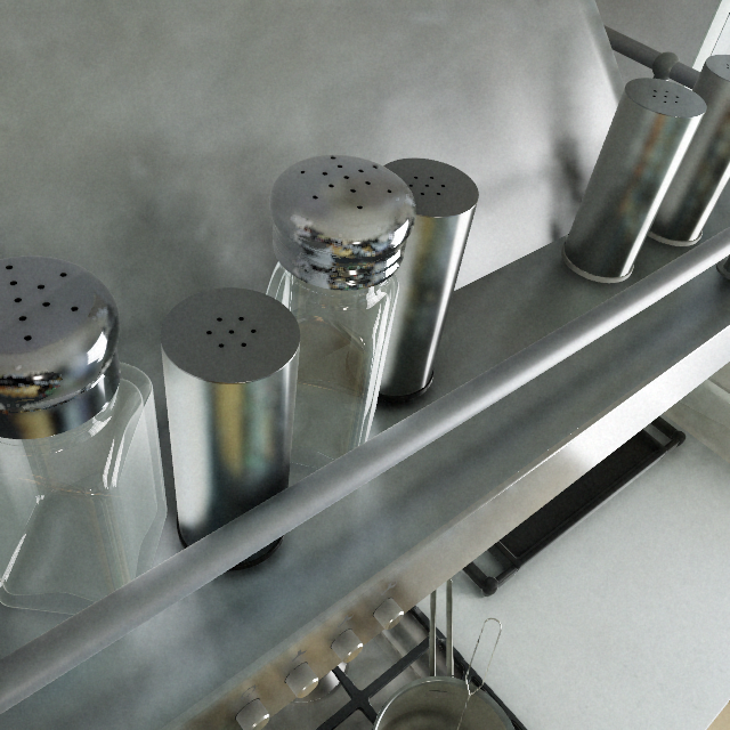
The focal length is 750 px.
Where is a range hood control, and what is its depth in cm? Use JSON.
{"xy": [302, 688], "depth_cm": 21.8}
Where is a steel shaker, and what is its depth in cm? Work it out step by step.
Location: (639, 130)
Edge pixels: (583, 276), (673, 82)
Size in the image = √((673 - 583)² + (276 - 82)²) = 214 px
True size ≈ 8.5 cm
Depth = focal length · true size / size in the image = 750 · 8.5 / 214 = 29.8 cm
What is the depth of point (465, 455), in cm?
25.9
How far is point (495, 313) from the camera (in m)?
0.31
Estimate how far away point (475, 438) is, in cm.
26.5
